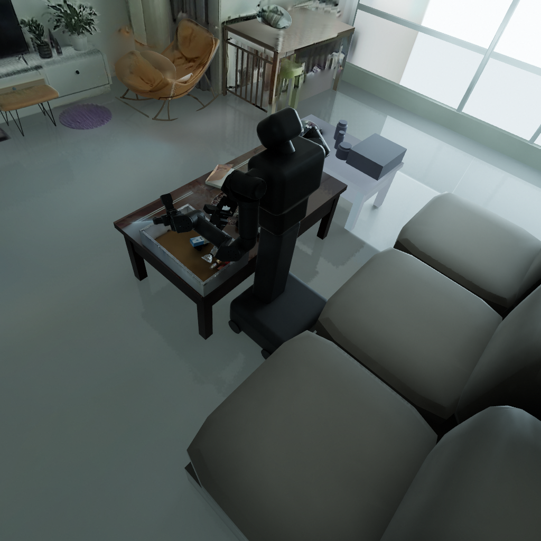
(1) In three-dimensional space, how far apart are the point at (479,455) and the point at (305,416), in centimetres? Return JSON.
Solution: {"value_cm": 69}
(2) In three-dimensional space, how far apart are the point at (205,277) and the point at (516,264), in centimetres? Return JSON.
Solution: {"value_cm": 200}
(3) In three-dimensional space, how far apart are the point at (254,316) and the point at (457,230), in centimetres? Return JSON.
Solution: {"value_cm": 155}
(4) Is the point at (254,316) nearer the camera than the point at (457,230), or is it the reverse? Return JSON.
Solution: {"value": "point at (254,316)"}
(5) Is the point at (305,416) at less than 400 cm from the camera? Return JSON.
Solution: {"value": true}
(6) What is the depth value of the point at (429,308), in centimetres? Return JSON.
Solution: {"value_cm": 205}
(7) Distance of the point at (479,455) from the lens, in centimetres? Return JSON.
Solution: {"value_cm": 110}
(8) The point at (516,264): how much farther than the point at (205,277), in centimetres? Return JSON.
Solution: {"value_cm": 46}
